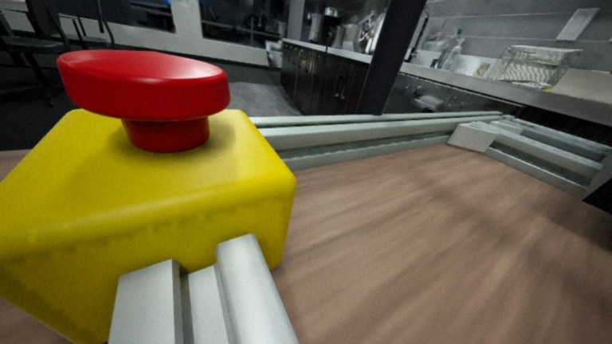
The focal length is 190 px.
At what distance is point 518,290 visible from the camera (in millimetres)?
106

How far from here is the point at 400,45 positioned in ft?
0.599

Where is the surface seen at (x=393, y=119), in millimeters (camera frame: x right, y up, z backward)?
(109, 65, -239)

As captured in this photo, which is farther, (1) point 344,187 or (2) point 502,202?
(2) point 502,202

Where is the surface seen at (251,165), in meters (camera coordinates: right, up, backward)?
(-0.018, 0.002, -0.064)

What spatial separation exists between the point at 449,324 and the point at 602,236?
0.672ft

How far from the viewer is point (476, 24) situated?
1.200 meters

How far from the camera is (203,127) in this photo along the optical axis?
65mm

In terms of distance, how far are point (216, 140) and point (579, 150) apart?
1.601 feet

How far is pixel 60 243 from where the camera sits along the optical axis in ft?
0.124

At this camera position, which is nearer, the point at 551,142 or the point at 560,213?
the point at 560,213

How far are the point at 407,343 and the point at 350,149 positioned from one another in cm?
15.0

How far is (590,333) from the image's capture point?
0.307 feet

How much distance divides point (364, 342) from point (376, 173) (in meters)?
0.136

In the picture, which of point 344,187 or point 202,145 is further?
point 344,187

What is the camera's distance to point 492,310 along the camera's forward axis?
0.310 feet

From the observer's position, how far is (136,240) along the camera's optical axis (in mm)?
45
